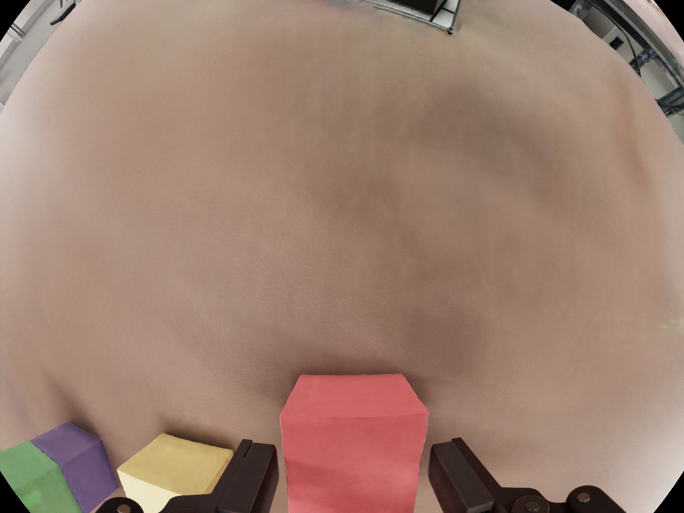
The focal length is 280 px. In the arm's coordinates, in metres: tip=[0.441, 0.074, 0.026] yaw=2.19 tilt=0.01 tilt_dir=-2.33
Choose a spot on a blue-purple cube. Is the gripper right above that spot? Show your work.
Blue-purple cube: pixel (94, 450)
Going straight down, the gripper lands at: (351, 415)
Gap right in the picture ≈ -0.223 m
Gap up in the picture ≈ -0.075 m
Picture right, in the arm's axes = (cos(yaw), sin(yaw)) = (cos(2.19), sin(2.19)) = (-0.580, 0.814)
Picture up, in the arm's axes = (-sin(yaw), cos(yaw)) = (-0.814, -0.580)
Move = gap right × picture right + gap up × picture up = -0.223 × (-0.580, 0.814) + (-0.075) × (-0.814, -0.580) = (0.190, -0.138) m
New position = tip + move = (0.441, 0.074) + (0.190, -0.138) = (0.631, -0.064) m
Length of the move = √(0.190² + (-0.138)²) = 0.235 m
Lined up (within 0.02 m)? 0.235 ≥ 0.02, so no
